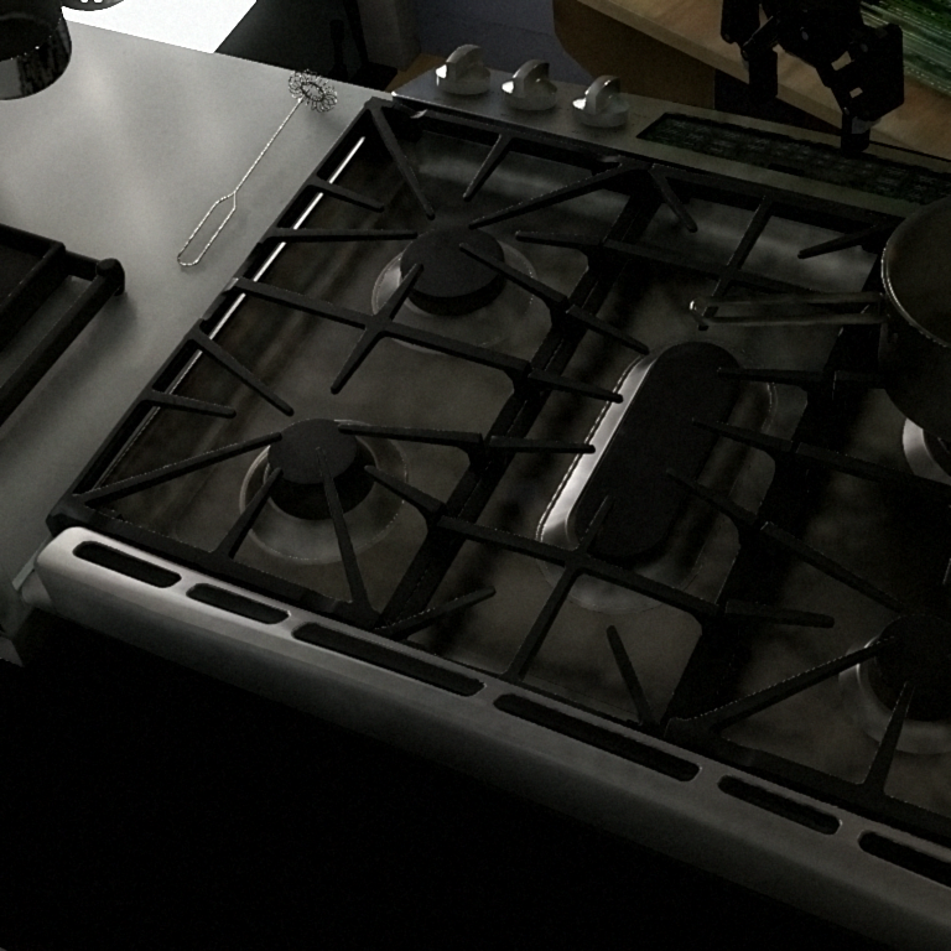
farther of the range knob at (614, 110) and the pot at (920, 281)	the range knob
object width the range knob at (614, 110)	0.05 m
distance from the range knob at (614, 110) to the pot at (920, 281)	0.36 m
